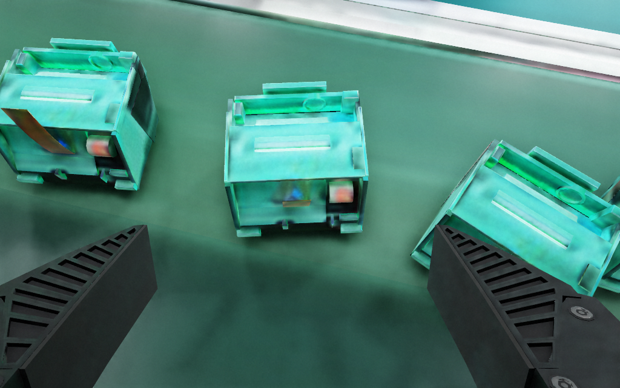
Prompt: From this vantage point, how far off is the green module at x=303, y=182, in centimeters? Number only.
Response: 20.3

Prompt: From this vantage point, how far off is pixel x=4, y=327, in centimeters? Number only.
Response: 9.1

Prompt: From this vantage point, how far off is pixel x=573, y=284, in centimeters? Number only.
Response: 17.7

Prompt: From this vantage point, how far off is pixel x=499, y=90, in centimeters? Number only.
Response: 26.8

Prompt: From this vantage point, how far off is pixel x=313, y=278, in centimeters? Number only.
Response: 22.3

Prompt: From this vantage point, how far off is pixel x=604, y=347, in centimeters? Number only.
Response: 8.5

